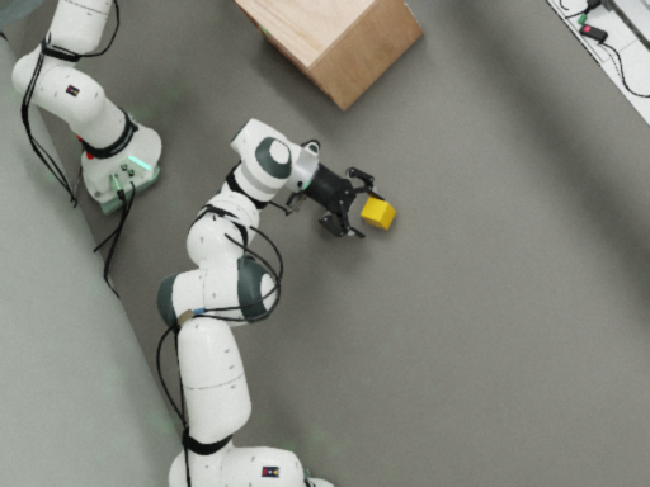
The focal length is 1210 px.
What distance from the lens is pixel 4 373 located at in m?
2.12

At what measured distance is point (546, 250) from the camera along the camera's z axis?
246.8cm

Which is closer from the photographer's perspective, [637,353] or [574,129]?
[637,353]

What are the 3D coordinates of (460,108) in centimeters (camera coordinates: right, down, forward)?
(30.1, -30.1, 268.6)

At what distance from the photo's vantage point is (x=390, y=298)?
8.448 feet

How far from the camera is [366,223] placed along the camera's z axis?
8.766ft

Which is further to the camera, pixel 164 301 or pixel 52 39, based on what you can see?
pixel 52 39

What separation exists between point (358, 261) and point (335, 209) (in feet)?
0.45

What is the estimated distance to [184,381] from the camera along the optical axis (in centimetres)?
209.7

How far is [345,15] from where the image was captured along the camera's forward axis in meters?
2.65

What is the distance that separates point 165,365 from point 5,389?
0.69m

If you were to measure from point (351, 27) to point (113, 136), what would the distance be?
2.064 feet

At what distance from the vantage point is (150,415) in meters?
2.61

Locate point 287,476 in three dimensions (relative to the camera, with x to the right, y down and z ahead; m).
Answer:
(-0.065, 0.403, 2.090)

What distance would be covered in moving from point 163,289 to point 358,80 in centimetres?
84.7

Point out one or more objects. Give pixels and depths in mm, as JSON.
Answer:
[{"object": "yellow block", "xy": [381, 216], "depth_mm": 2604}]

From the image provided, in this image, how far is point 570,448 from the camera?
2291 mm
